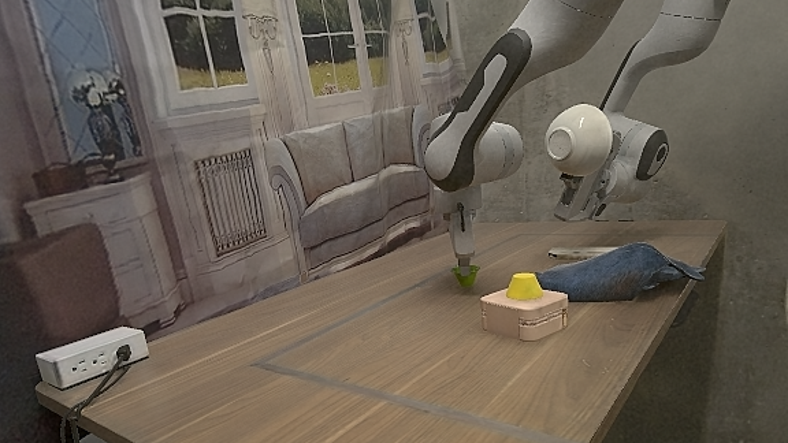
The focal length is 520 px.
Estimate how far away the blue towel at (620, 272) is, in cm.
89.3
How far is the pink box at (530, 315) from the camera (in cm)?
73.2
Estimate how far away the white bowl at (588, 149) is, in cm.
100.8
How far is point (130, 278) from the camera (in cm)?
90.0
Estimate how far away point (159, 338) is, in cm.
95.4
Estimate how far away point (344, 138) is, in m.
1.271
